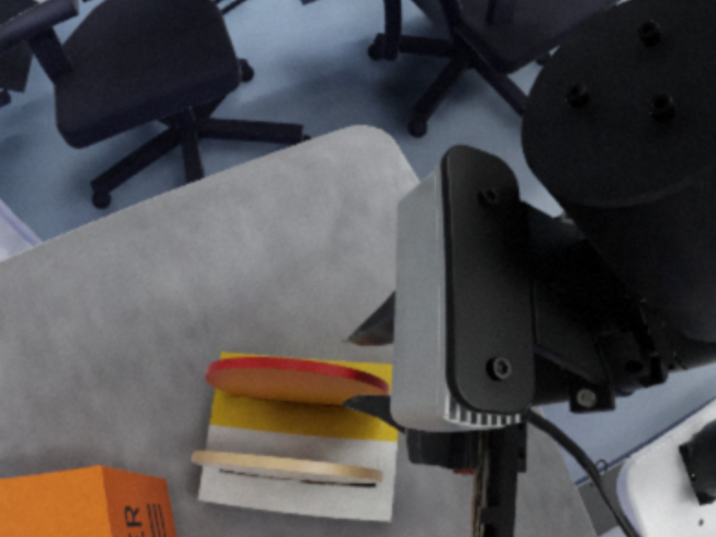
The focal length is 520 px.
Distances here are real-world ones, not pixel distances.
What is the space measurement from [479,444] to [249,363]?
0.128 meters

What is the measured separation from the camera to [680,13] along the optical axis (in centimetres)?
9.2

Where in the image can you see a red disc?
(258, 377)

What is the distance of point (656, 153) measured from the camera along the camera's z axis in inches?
3.37

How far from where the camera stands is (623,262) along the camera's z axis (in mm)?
108

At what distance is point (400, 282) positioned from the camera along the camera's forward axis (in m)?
0.141

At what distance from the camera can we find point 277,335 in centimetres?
39.1

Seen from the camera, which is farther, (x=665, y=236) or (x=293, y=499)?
(x=293, y=499)

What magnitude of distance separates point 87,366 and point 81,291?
71 mm

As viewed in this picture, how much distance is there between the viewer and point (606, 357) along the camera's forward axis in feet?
0.485

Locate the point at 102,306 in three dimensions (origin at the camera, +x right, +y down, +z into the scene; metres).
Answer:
(-0.214, 0.033, 0.401)

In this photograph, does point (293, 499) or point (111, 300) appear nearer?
point (293, 499)

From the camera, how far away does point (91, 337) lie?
38.8 cm

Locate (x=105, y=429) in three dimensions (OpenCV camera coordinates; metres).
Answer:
(-0.191, 0.127, 0.356)

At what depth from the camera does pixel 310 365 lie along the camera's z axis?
0.857 feet

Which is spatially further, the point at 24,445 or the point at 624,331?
the point at 24,445

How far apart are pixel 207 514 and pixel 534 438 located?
0.240 metres

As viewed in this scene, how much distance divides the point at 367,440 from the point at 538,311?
22.6cm
